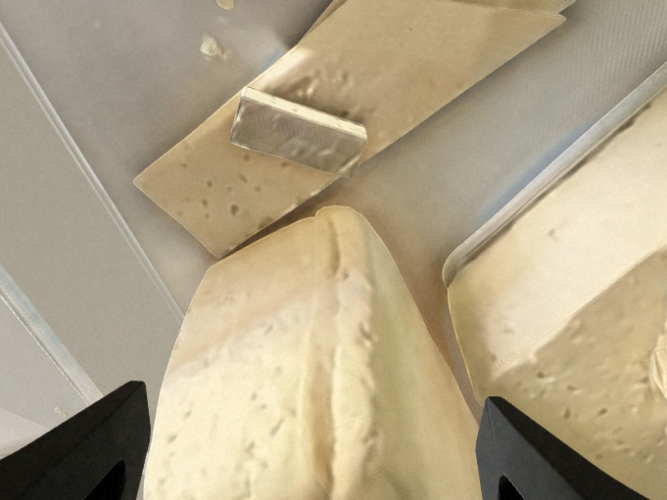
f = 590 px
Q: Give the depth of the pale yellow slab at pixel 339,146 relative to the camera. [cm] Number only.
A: 21.8
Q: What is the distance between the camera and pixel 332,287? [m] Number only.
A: 0.196
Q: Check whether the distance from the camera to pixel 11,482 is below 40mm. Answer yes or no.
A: no
